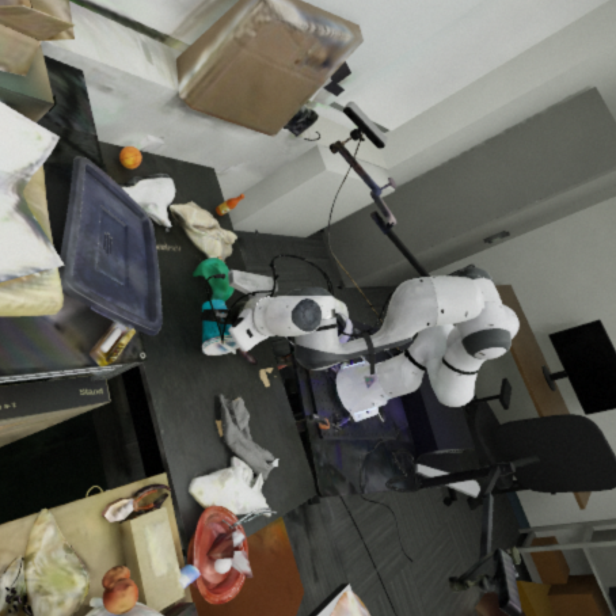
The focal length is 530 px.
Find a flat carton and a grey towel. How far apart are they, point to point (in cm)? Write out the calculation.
Flat carton: at (250, 59), depth ≈ 172.5 cm
Grey towel: at (229, 413), depth ≈ 133.8 cm
Gap in the image plane ≈ 103.7 cm
Depth gap = 172.5 - 133.8 = 38.7 cm
Distance = √(gap in the image plane² + depth gap²) = √(103.7² + 38.7²) = 110.7 cm
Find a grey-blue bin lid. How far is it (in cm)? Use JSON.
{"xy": [91, 242], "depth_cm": 108.8}
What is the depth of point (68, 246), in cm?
99.9
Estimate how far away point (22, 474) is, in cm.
164.5
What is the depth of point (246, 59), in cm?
171.6
